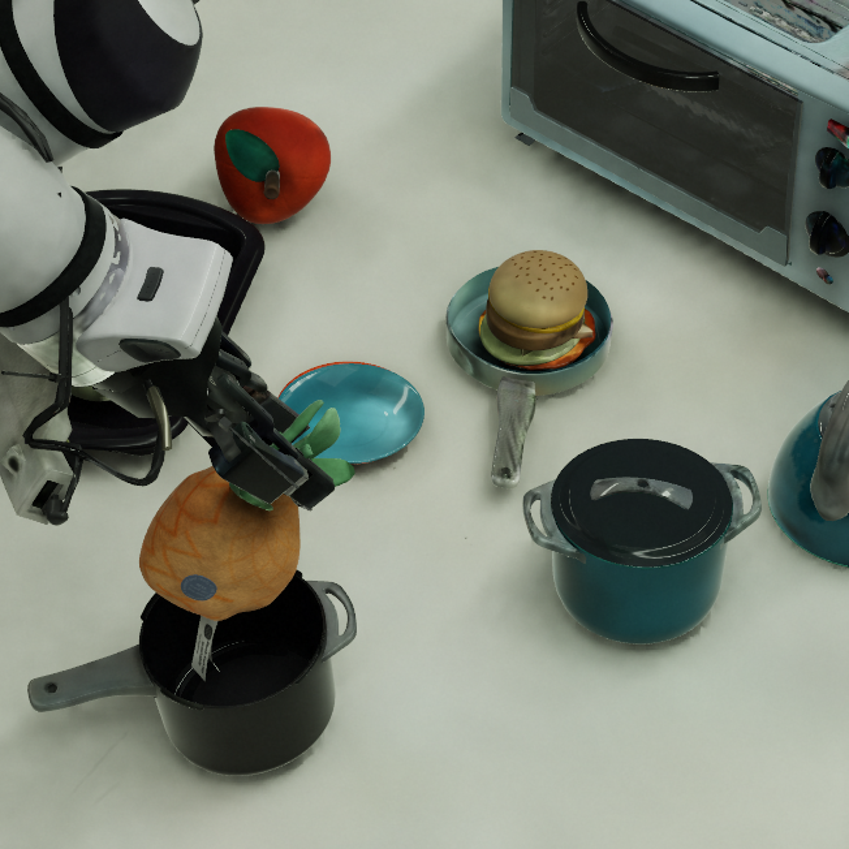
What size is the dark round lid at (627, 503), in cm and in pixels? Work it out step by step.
True span ≈ 11.3 cm
Opposite edges: (551, 503), (731, 503)
Span in pixels = 731 − 551 = 180 px
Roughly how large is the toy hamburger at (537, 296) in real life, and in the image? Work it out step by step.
True span ≈ 8.1 cm
Opposite edges: (537, 250), (537, 369)
Span in pixels = 369 − 250 = 119 px
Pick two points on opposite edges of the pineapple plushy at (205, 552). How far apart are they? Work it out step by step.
True span ≈ 8.6 cm
Opposite edges: (157, 511), (266, 605)
Span in pixels = √((266 − 157)² + (605 − 511)²) = 144 px
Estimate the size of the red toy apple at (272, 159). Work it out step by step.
True span ≈ 8.1 cm
Opposite edges: (272, 106), (272, 223)
Span in pixels = 223 − 106 = 117 px
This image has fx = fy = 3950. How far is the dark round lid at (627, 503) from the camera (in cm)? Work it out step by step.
Depth = focal length × true span / span in pixels = 3950 × 11.3 / 180 = 248.0 cm
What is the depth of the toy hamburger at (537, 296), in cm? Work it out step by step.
Depth = focal length × true span / span in pixels = 3950 × 8.1 / 119 = 268.9 cm
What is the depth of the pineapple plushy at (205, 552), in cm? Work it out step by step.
Depth = focal length × true span / span in pixels = 3950 × 8.6 / 144 = 235.9 cm
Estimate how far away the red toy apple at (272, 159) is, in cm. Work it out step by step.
Depth = focal length × true span / span in pixels = 3950 × 8.1 / 117 = 273.5 cm
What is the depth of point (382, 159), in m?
2.834
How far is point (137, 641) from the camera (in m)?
2.503
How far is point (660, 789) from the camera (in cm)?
241.3
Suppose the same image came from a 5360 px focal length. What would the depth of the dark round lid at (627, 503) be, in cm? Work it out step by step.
Depth = focal length × true span / span in pixels = 5360 × 11.3 / 180 = 336.5 cm
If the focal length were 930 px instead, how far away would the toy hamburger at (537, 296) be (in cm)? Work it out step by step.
Depth = focal length × true span / span in pixels = 930 × 8.1 / 119 = 63.3 cm
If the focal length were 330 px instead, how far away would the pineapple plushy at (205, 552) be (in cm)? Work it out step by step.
Depth = focal length × true span / span in pixels = 330 × 8.6 / 144 = 19.7 cm
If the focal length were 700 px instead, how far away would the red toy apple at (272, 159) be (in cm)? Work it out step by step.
Depth = focal length × true span / span in pixels = 700 × 8.1 / 117 = 48.5 cm
